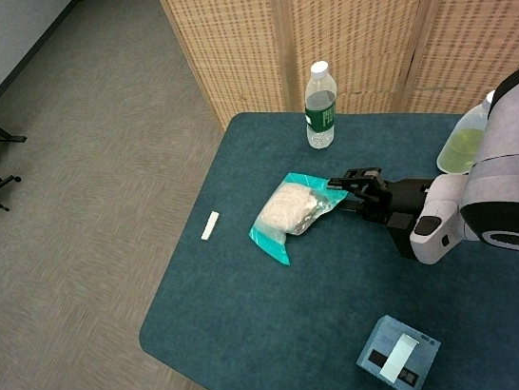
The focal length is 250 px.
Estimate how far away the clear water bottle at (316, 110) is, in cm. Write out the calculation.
True size ~ 6.1 cm
Endpoints: (305, 110), (334, 110)
Size in pixels = 334 - 305 = 29 px
Distance from the camera = focal length * true size / size in pixels = 250 * 6.1 / 29 = 52.6 cm
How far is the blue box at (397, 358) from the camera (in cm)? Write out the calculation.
True size ~ 8.6 cm
Endpoints: (385, 382), (413, 328)
Size in pixels = sqrt((413 - 385)**2 + (382 - 328)**2) = 61 px
Distance from the camera = focal length * true size / size in pixels = 250 * 8.6 / 61 = 35.2 cm
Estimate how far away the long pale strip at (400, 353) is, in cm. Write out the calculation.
True size ~ 6.6 cm
Endpoints: (386, 377), (411, 337)
Size in pixels = sqrt((411 - 386)**2 + (377 - 337)**2) = 47 px
Distance from the camera = focal length * true size / size in pixels = 250 * 6.6 / 47 = 35.1 cm
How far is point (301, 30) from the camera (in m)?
0.833
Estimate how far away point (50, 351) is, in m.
1.571
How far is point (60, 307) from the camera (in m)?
1.696
